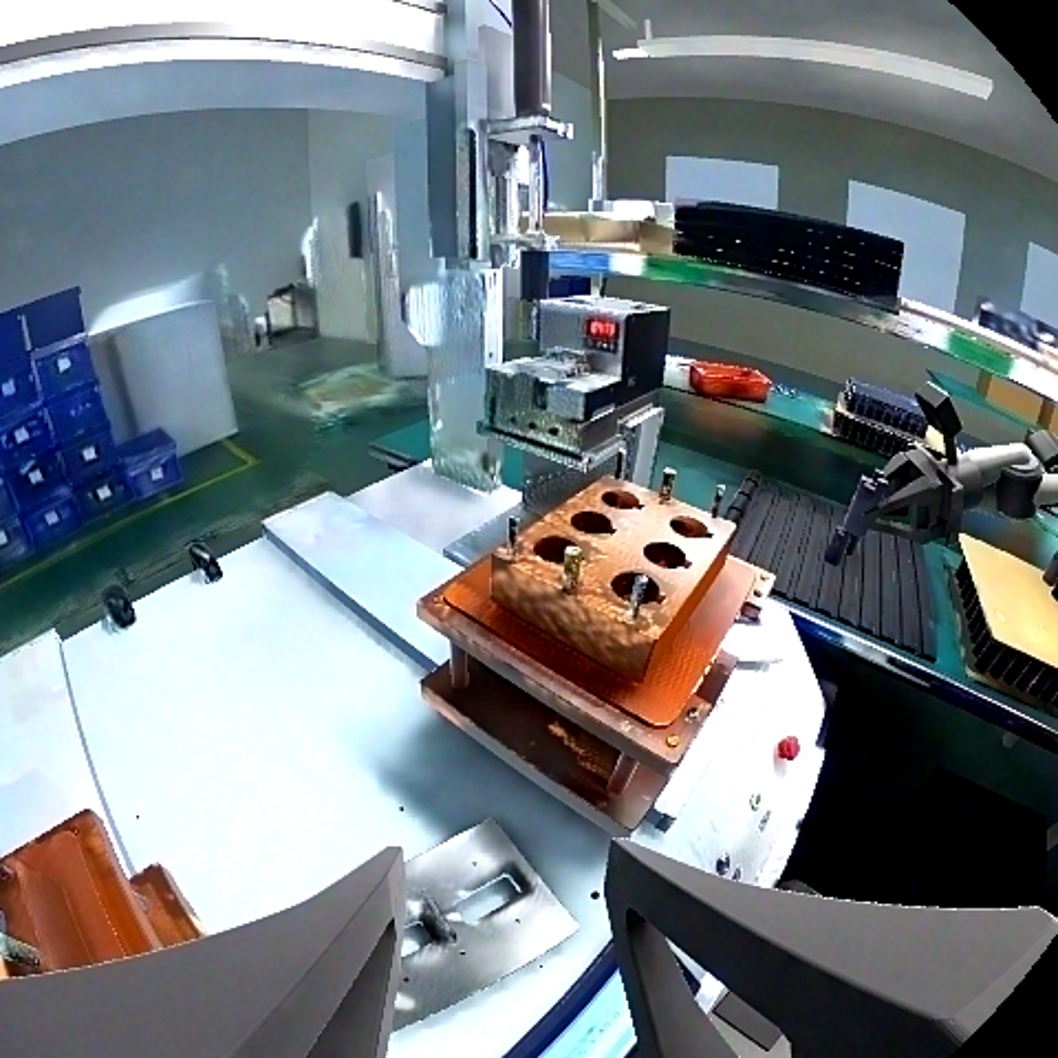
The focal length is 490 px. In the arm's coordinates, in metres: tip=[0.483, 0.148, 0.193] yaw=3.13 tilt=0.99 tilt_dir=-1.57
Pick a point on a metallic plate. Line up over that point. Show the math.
Metallic plate: at (501, 937)
Where the gripper would land: (487, 974)
Offset right in the image ≈ 0.010 m
Offset up in the image ≈ 0.026 m
Image right, in the arm's axes = (cos(yaw), sin(yaw)) = (cos(3.13), sin(3.13)) = (-1.000, 0.012)
Image up, in the arm's axes = (-sin(yaw), cos(yaw)) = (-0.012, -1.000)
Move = offset right × image right + offset up × image up = 0.010 × (-1.000, 0.012) + 0.026 × (-0.012, -1.000) = (-0.010, -0.026) m
Goal = tip + move = (0.483, 0.148) + (-0.010, -0.026) = (0.473, 0.122) m
Length of the move = √((-0.010)² + (-0.026)²) = 0.028 m
Lined up before the move (within 0.02 m)? 0.028 ≥ 0.02, so no
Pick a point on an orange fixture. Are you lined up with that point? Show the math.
Orange fixture: at (580, 660)
Where the gripper would land: (487, 974)
Offset right in the image ≈ 0.055 m
Offset up in the image ≈ 0.160 m
Image right, in the arm's axes = (cos(yaw), sin(yaw)) = (cos(3.13), sin(3.13)) = (-1.000, 0.012)
Image up, in the arm's axes = (-sin(yaw), cos(yaw)) = (-0.012, -1.000)
Move = offset right × image right + offset up × image up = 0.055 × (-1.000, 0.012) + 0.160 × (-0.012, -1.000) = (-0.057, -0.159) m
Goal = tip + move = (0.483, 0.148) + (-0.057, -0.159) = (0.426, -0.011) m
Length of the move = √((-0.057)² + (-0.159)²) = 0.169 m
Lined up (within 0.02 m)? 0.169 ≥ 0.02, so no
